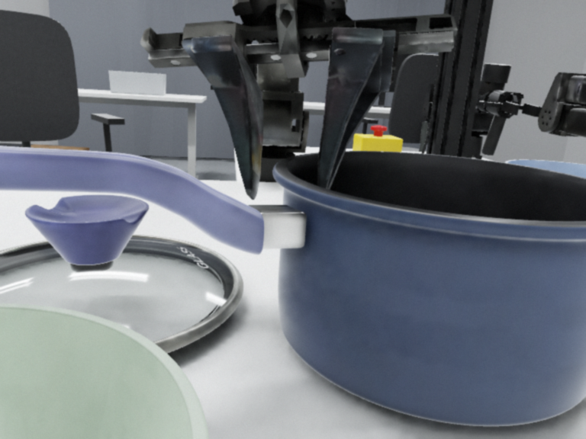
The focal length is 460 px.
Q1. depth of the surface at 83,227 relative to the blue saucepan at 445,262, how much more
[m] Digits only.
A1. 0.065

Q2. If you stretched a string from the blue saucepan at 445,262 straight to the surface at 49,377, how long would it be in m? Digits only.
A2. 0.130

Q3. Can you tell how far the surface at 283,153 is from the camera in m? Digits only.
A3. 0.627

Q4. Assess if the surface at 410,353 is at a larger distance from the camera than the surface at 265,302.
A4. no

